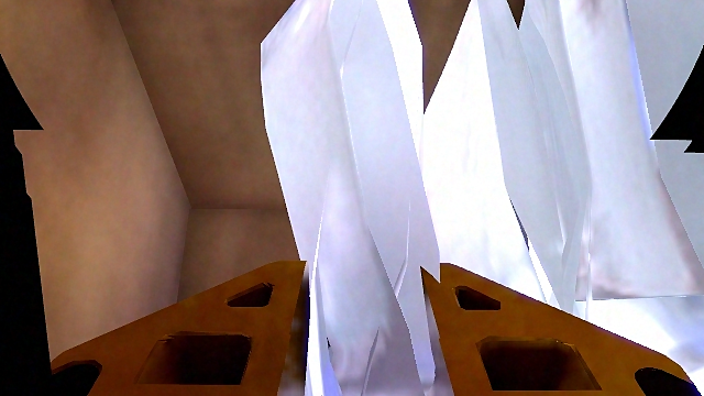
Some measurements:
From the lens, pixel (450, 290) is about 98 millimetres away.
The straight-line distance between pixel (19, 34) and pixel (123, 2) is 41 millimetres.
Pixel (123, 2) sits 142 millimetres from the camera.
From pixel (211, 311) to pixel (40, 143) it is 40 millimetres.
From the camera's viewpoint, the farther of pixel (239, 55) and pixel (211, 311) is pixel (239, 55).
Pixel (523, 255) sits 103 millimetres from the camera.
